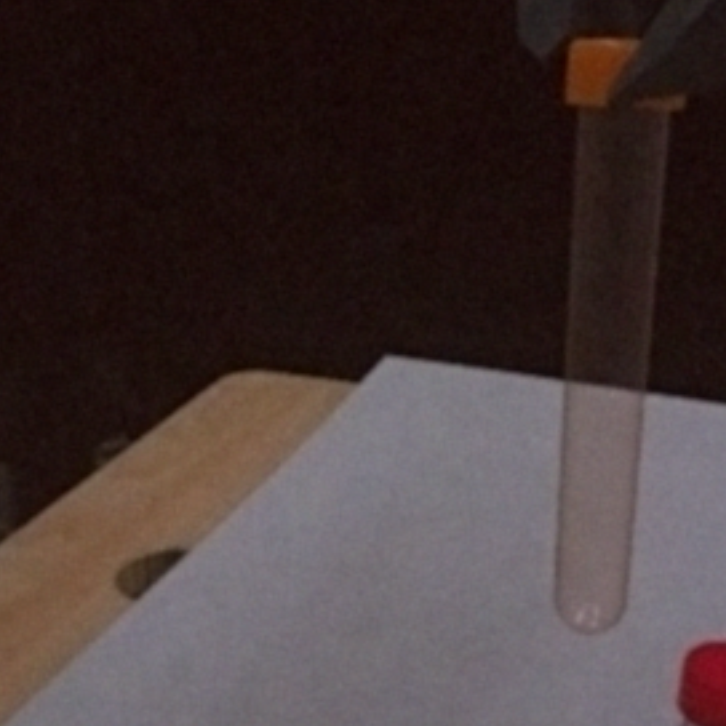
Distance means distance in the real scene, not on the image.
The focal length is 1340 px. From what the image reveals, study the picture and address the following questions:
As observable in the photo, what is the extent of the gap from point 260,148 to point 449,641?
1239 mm

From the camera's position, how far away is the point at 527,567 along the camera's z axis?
1.835 ft

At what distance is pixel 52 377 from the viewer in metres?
1.697

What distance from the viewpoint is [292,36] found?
160.4cm

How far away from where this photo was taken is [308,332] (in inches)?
68.85

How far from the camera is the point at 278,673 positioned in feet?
1.590

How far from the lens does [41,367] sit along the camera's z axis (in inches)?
66.84

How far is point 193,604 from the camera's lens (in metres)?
0.529

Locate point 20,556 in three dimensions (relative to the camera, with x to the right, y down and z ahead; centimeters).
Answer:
(-15.3, 8.7, 60.7)

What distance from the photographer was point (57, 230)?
1.639 m

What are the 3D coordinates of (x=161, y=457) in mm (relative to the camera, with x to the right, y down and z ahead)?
(-106, 50, 709)
